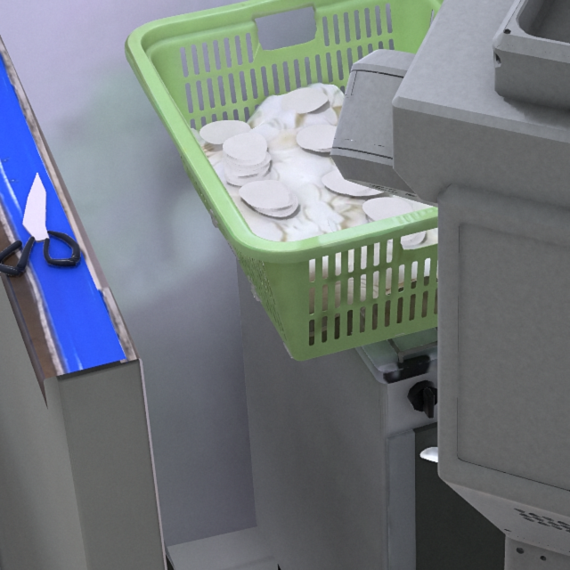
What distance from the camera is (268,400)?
8.596 feet

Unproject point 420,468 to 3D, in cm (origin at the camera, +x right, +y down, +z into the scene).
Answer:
(15.9, 21.6, 218.7)

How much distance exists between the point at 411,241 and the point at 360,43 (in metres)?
0.384

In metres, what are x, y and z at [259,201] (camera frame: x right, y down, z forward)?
(-0.030, -0.098, 2.186)

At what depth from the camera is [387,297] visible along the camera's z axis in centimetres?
203.7

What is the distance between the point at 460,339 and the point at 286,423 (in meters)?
1.187

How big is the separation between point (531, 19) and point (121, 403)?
501 millimetres

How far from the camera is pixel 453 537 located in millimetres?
2276

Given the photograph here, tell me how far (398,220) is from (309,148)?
362 millimetres

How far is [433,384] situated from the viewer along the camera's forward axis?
2.125 metres

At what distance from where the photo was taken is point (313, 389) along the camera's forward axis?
2.382 metres

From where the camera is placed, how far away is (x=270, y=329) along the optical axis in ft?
8.236

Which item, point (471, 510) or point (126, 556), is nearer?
point (126, 556)

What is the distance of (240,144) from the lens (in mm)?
2288

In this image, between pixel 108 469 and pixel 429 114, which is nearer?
pixel 429 114

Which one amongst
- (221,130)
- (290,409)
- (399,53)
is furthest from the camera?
(290,409)

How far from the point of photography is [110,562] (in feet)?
5.515
